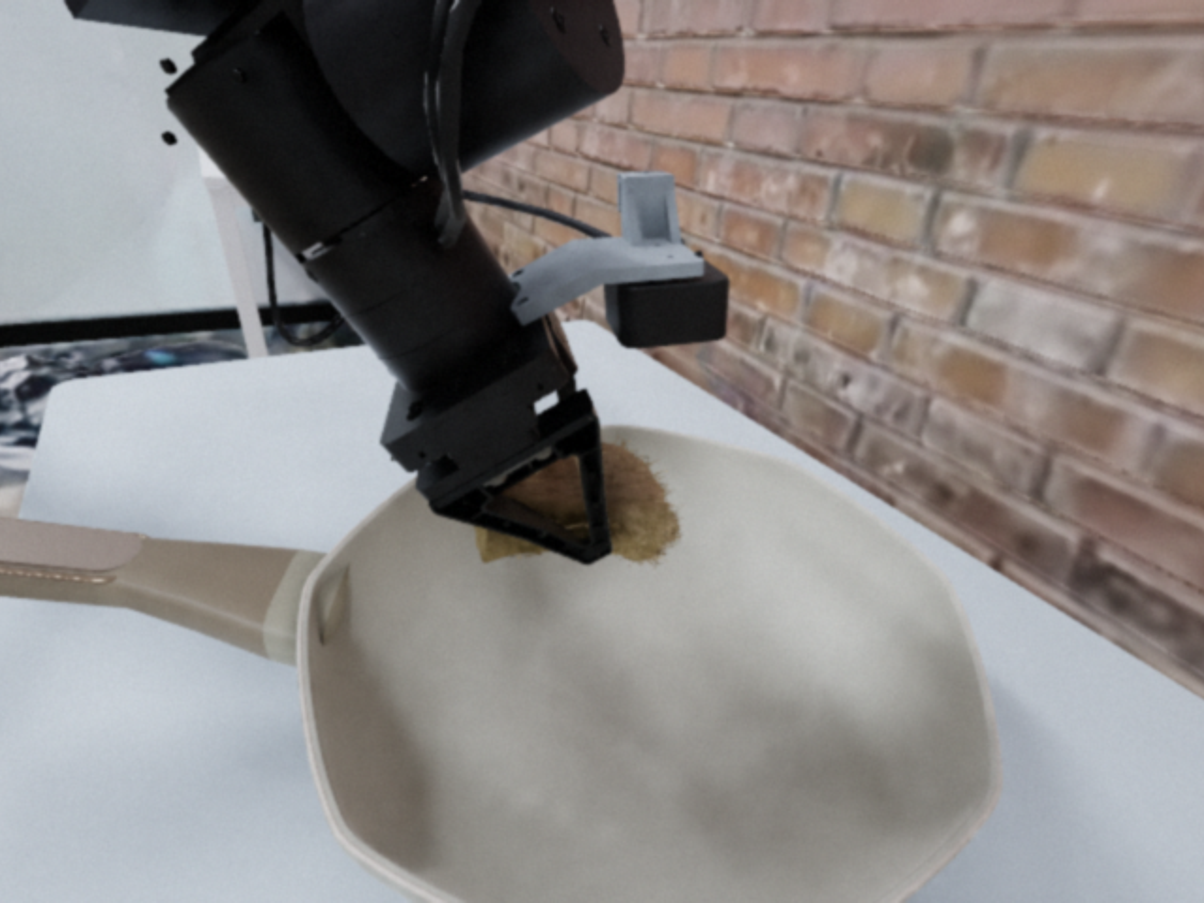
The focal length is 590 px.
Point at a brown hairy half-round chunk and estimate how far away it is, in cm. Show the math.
Location: (634, 538)
Opposite edges: (639, 457), (647, 562)
Span in pixels = √((647 - 639)² + (562 - 457)²) = 105 px
Physical span ≈ 4.9 cm
Depth = focal length · physical span / span in pixels = 590 · 4.9 / 105 = 27.5 cm
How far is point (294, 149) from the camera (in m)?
0.165
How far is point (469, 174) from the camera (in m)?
1.581
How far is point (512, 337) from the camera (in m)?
0.214
